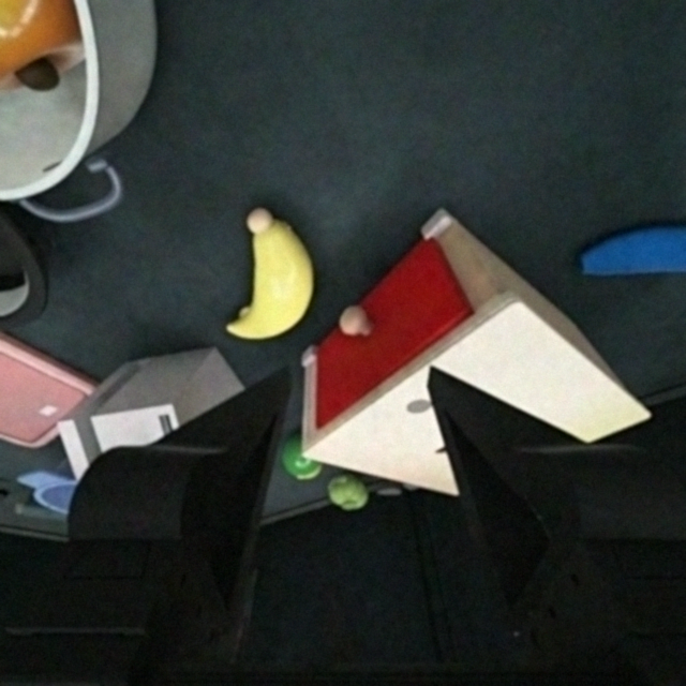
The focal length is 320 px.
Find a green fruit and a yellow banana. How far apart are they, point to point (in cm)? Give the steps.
Green fruit: pixel (346, 492), depth: about 41.4 cm
Yellow banana: pixel (280, 252), depth: about 17.0 cm
Difference in the image plane: about 24.2 cm
Depth difference = 41.4 - 17.0 = 24.4 cm
Distance = sqrt(difference in the image plane^2 + depth difference^2) = sqrt(24.2^2 + 24.4^2) = 34.4 cm
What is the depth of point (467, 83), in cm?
14.1
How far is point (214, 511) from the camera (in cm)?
9.0
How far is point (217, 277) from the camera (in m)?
0.206
